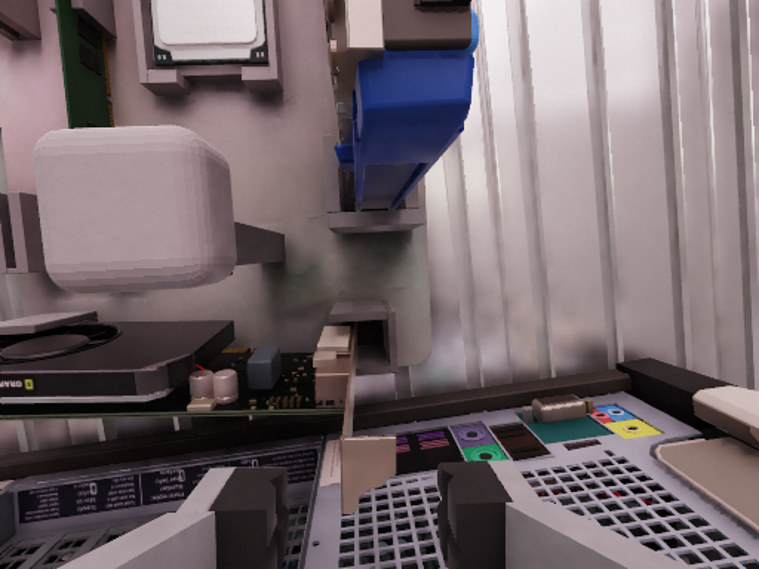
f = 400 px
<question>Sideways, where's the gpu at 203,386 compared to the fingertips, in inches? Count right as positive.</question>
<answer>-2.2</answer>
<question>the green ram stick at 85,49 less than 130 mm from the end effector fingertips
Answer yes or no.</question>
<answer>no</answer>
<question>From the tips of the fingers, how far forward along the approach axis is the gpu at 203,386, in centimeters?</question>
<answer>5.9</answer>
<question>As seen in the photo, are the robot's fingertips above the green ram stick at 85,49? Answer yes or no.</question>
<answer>no</answer>
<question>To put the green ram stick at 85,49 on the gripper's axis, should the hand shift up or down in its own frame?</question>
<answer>up</answer>
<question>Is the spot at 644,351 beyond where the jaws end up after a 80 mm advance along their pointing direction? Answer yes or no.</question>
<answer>yes</answer>
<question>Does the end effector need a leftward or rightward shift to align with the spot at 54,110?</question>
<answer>left</answer>
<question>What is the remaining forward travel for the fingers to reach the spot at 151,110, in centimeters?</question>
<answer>12.2</answer>
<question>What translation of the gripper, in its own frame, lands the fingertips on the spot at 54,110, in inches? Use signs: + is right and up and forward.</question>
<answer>-5.9, 4.9, 4.8</answer>
